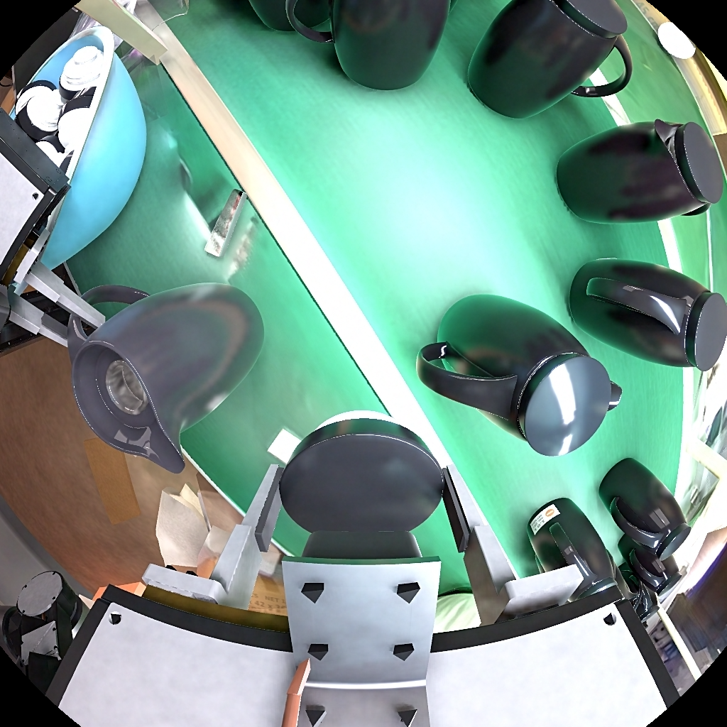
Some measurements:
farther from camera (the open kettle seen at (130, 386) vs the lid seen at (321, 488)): The open kettle.
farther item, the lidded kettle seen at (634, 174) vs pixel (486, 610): The lidded kettle seen at (634, 174).
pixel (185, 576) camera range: 7.0cm.
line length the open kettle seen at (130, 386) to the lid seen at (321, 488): 20.2cm.
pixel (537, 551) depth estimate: 44.0cm.
